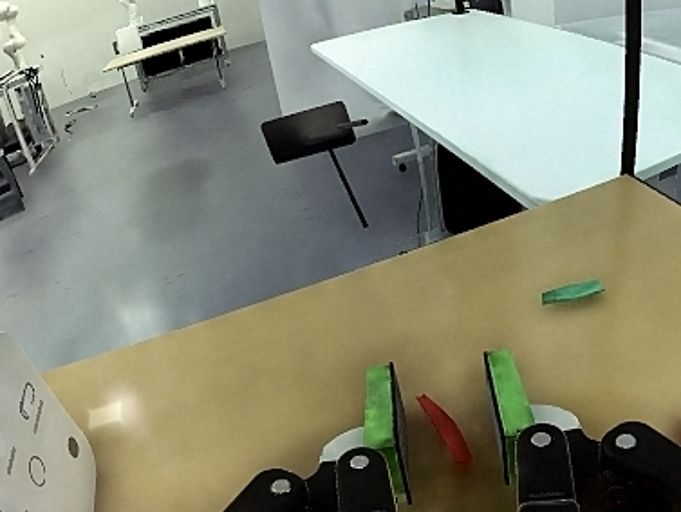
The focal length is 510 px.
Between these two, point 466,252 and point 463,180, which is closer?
point 466,252

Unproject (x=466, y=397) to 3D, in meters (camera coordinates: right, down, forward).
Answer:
(0.040, 0.047, 0.161)

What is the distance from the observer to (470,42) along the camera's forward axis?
1.242 metres

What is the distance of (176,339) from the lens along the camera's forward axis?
21.5 cm

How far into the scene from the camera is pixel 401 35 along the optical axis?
4.732ft

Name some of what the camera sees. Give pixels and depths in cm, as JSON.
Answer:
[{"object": "small red scrap", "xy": [443, 422], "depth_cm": 15.2}]

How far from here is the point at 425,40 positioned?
133.3 centimetres

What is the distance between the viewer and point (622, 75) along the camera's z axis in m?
0.873

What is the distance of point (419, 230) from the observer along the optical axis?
207.9cm

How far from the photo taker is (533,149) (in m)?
0.673

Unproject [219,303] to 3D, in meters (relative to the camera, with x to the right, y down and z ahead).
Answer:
(-0.469, 0.183, 1.955)

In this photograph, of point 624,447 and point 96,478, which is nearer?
point 624,447

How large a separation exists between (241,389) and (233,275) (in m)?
1.942

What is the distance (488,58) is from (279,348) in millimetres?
1076

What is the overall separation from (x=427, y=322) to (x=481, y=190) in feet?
4.862

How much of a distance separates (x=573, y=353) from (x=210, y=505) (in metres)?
0.130

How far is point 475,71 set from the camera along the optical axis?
101.8 cm

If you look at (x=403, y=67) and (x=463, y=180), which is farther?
(x=463, y=180)
